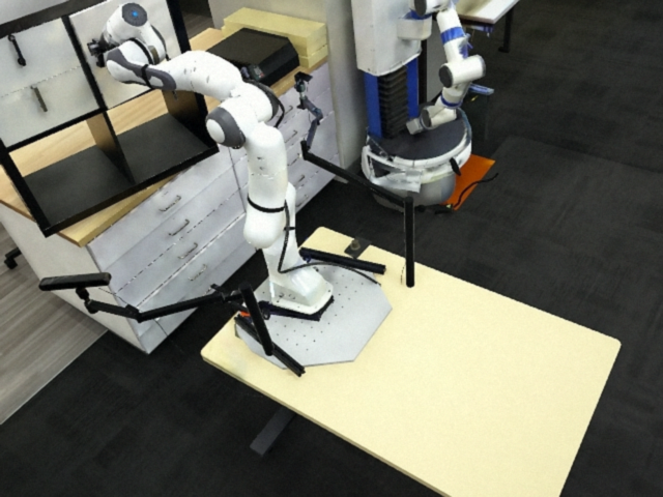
Between the spot at (575, 399) and the dark grey slab seen at (231, 49), the one that lies farther from the camera is the dark grey slab seen at (231, 49).
The picture puts the foam block seen at (263, 22) at a depth of 3.05 meters.
The segment joining the dark grey slab seen at (231, 49) and the counter drawer seen at (208, 230) has a length of 0.86 meters.
